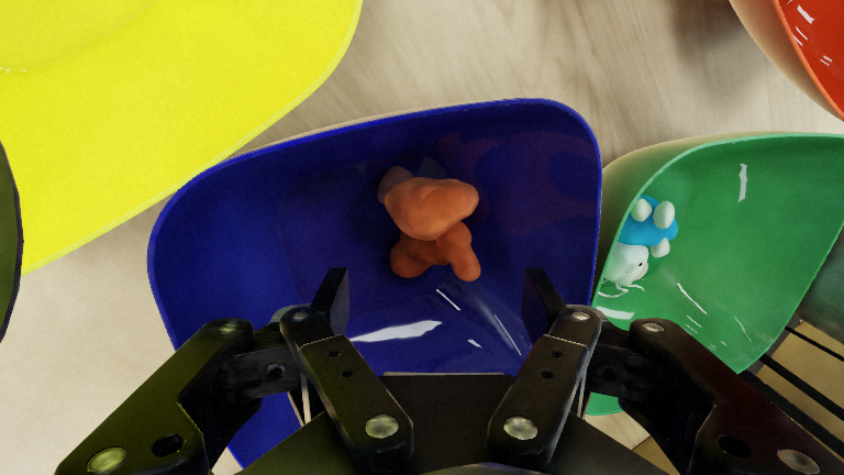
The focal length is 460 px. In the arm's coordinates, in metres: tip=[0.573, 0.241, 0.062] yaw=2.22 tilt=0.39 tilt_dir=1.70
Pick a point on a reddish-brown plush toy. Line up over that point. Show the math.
Reddish-brown plush toy: pixel (450, 202)
Where the gripper would land: (382, 203)
Gap right in the picture ≈ 0.029 m
Gap up in the picture ≈ 0.007 m
Picture right, in the arm's axes = (cos(yaw), sin(yaw)) = (cos(2.22), sin(2.22)) = (-0.605, 0.797)
Picture up, in the arm's axes = (-sin(yaw), cos(yaw)) = (-0.797, -0.605)
Move = gap right · picture right + gap up · picture up = 0.029 · (-0.605, 0.797) + 0.007 · (-0.797, -0.605) = (-0.023, 0.019) m
Goal = tip + move = (0.573, 0.241) + (-0.023, 0.019) = (0.550, 0.260) m
Distance to move = √((-0.023)² + 0.019²) = 0.030 m
Lined up before moving (within 0.02 m)? 0.030 ≥ 0.02, so no
